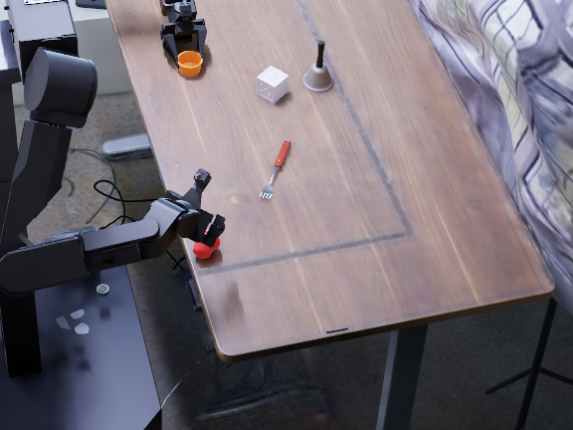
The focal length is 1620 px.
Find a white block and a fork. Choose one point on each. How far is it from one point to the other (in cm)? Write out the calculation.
White block: pixel (269, 86), depth ≈ 373.9 cm
Fork: pixel (287, 143), depth ≈ 366.1 cm
Gap across the image ≈ 14.5 cm
Depth gap = 373.9 - 366.1 = 7.8 cm
Straight-line distance = √(gap across the image² + depth gap²) = √(14.5² + 7.8²) = 16.5 cm
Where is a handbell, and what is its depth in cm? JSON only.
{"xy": [323, 81], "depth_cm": 379.3}
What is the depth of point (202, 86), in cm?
378.4
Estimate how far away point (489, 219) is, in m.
3.568
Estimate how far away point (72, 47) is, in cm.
315.1
